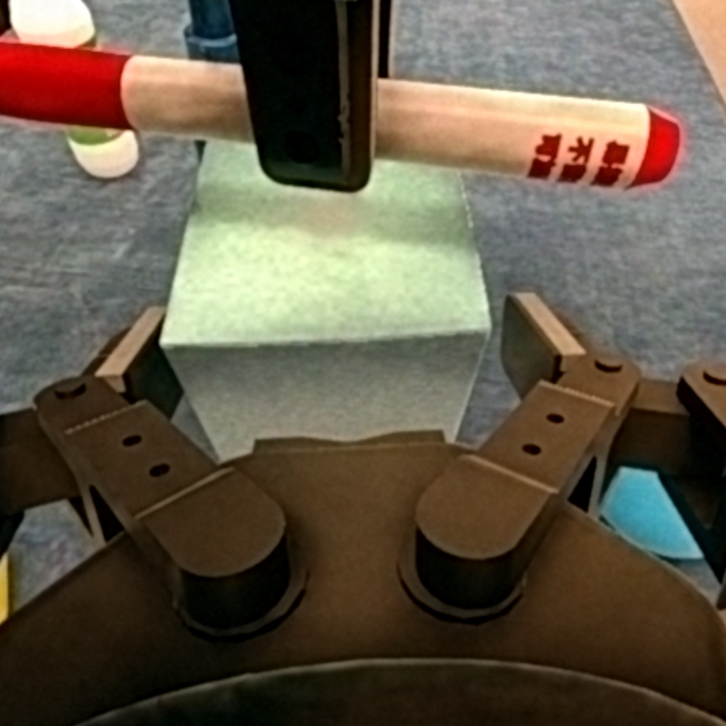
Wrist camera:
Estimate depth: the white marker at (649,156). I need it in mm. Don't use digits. ninety-six millimetres
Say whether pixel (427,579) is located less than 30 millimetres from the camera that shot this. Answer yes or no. no
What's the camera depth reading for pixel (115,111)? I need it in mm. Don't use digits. one hundred seven millimetres
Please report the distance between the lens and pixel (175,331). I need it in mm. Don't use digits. one hundred seventeen millimetres
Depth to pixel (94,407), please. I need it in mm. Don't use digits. ninety-eight millimetres
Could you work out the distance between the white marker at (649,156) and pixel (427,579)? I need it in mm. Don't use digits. eighty-four millimetres
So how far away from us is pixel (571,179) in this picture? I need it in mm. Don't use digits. one hundred three millimetres
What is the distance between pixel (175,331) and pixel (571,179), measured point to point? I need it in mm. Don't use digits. eighty-seven millimetres
